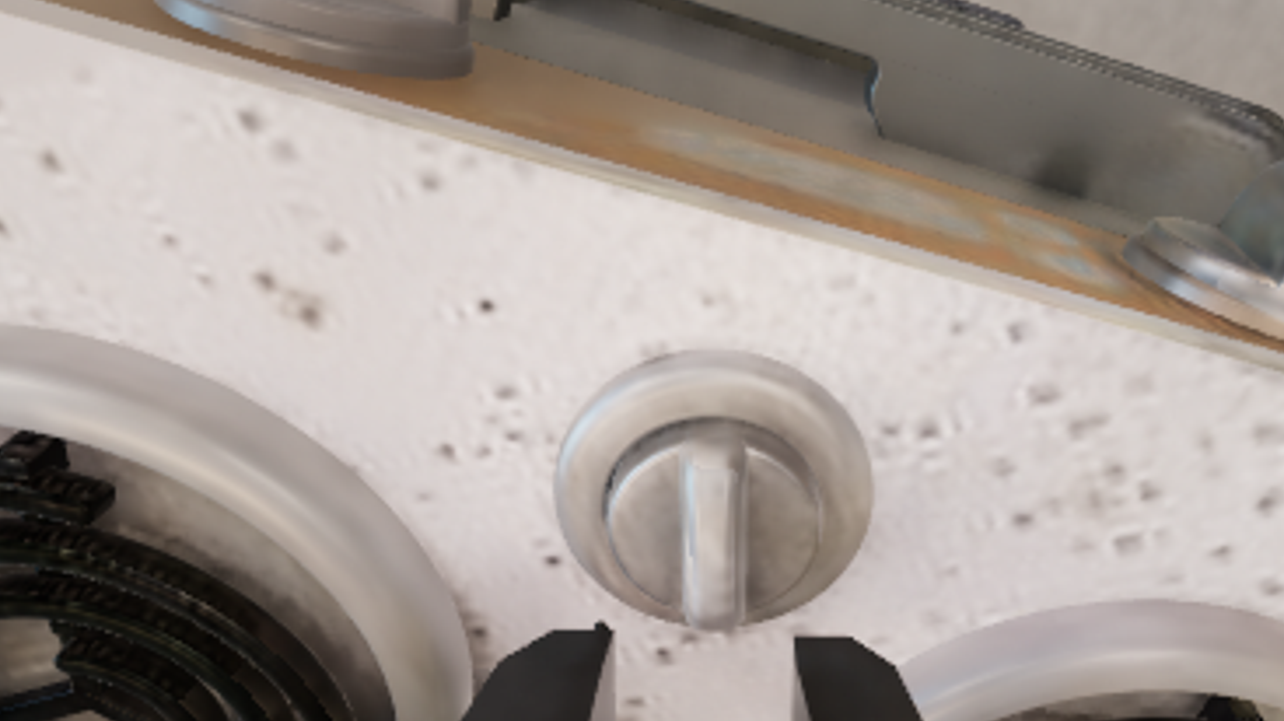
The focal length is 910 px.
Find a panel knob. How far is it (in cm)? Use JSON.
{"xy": [1275, 236], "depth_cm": 18.4}
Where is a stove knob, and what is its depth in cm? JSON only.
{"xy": [729, 526], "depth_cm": 13.7}
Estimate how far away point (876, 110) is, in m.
0.247
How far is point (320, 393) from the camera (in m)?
0.148
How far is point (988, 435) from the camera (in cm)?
15.1
